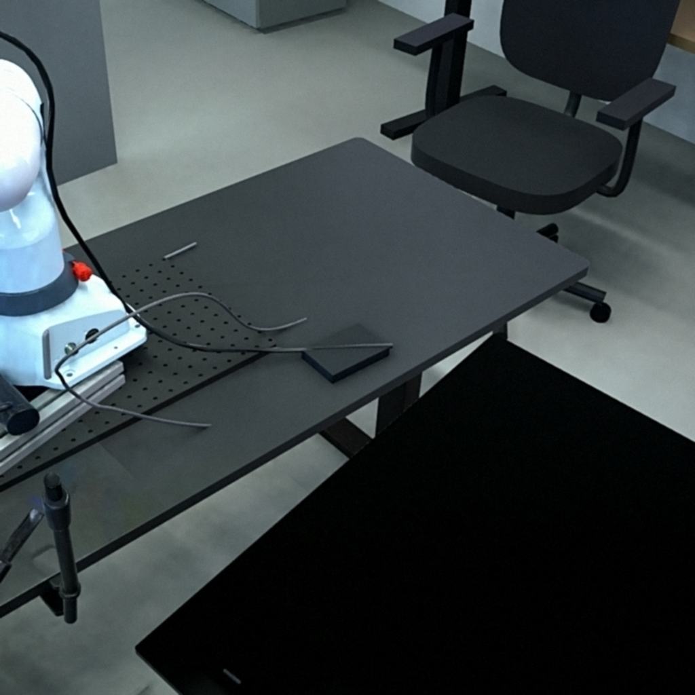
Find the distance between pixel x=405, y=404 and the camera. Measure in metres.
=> Looks like 2.1 meters.
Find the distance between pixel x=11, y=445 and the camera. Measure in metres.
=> Looks like 1.3 meters.
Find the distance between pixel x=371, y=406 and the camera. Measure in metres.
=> Looks like 2.5 meters.
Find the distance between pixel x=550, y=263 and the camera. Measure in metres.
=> Looks like 1.7 meters.
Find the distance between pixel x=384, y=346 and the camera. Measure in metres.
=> Looks like 1.5 meters.
